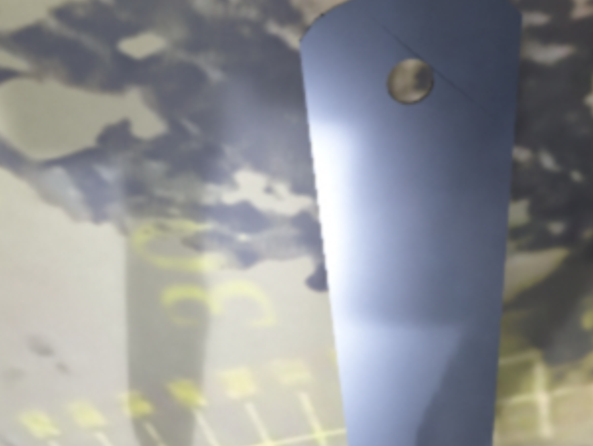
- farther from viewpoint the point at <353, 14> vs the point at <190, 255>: point at <190, 255>
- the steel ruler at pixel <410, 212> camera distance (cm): 8.8
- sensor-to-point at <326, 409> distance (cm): 11.2
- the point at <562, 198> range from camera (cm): 8.8
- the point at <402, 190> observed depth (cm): 8.6
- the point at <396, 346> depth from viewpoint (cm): 10.1
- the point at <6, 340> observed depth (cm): 10.4
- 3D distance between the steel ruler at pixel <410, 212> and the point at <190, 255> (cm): 3.3
